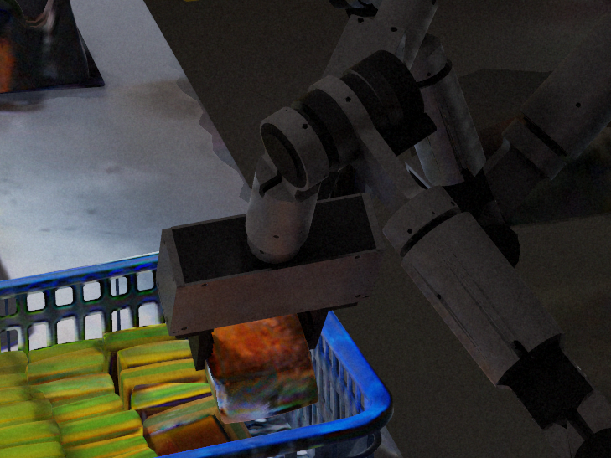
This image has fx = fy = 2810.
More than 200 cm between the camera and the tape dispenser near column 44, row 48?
Yes.
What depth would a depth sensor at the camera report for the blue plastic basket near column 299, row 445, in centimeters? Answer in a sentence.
The blue plastic basket near column 299, row 445 sits 216 cm from the camera.
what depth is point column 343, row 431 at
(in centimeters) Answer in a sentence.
From the lens, point column 343, row 431 is about 217 cm away.
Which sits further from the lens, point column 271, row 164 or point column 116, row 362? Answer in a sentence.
Looking at point column 116, row 362 and point column 271, row 164, the one further back is point column 116, row 362.
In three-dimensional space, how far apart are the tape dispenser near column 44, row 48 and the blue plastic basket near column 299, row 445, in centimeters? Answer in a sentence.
The segment joining the tape dispenser near column 44, row 48 and the blue plastic basket near column 299, row 445 has a length of 139 cm.
